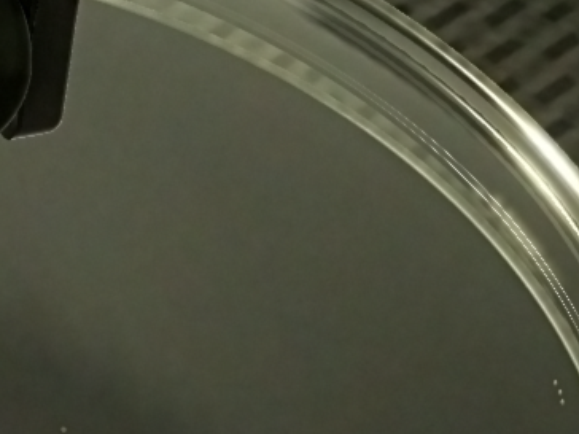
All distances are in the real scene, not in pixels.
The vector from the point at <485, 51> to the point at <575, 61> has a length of 2.2 centimeters.
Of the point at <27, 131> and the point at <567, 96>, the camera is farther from the point at <567, 96>.
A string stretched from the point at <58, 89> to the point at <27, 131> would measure 0.7 centimeters.
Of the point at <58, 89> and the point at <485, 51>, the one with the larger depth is the point at <485, 51>.
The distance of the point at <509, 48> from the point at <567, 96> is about 2.1 centimeters.
